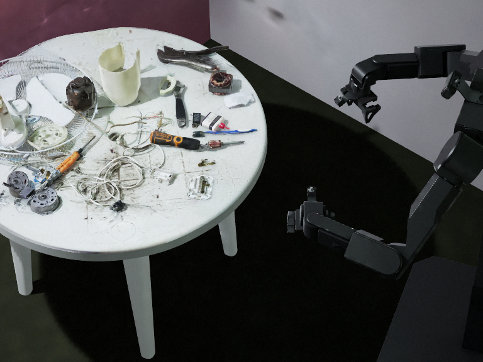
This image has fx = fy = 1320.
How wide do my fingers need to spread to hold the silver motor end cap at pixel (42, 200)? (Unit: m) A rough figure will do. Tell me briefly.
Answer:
Something like 0.1 metres.
